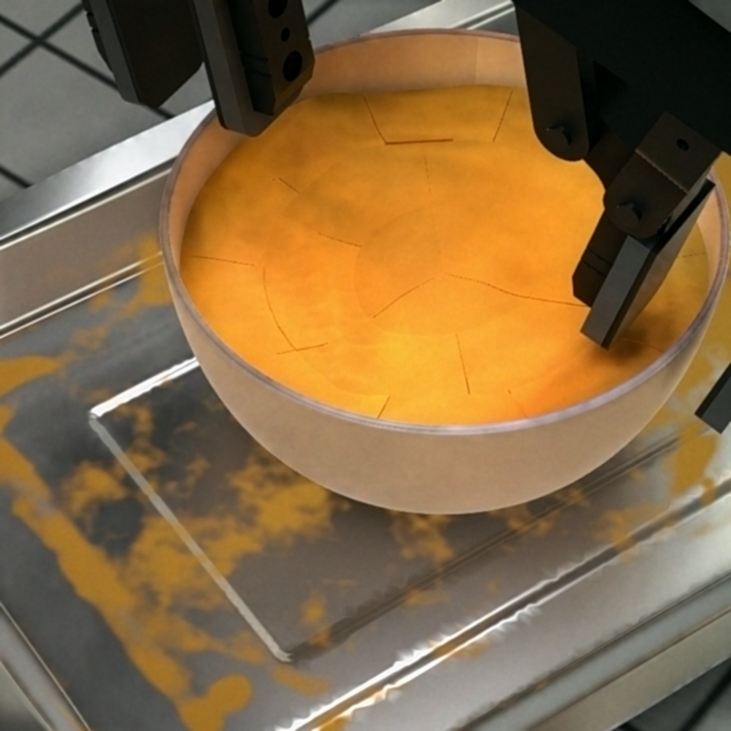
[request] Give me the direct distance from point column 718, row 60 to point column 466, row 96. In inches, please. No need to be exact.
[reply] 9 inches.
[request] Which is the more distant of point column 718, row 60 and point column 328, row 387?
[reply] Point column 328, row 387.
[request] Distance from point column 642, row 728 to point column 684, row 318 in inches? No need to be exact.
[reply] 3 inches.
[request] distance from camera to point column 466, row 96 in inches? No need to be exact.
[reply] 23 inches.
[request] Given point column 77, row 67 and point column 642, row 728, return the one closer to the camera.
[reply] Point column 642, row 728.
[request] For this image, is point column 313, row 99 less than 13 inches away from the camera? Reply YES or NO.
[reply] NO.
[request] How distant is point column 328, row 387 from point column 77, row 67 in inches? No need to be exact.
[reply] 6 inches.
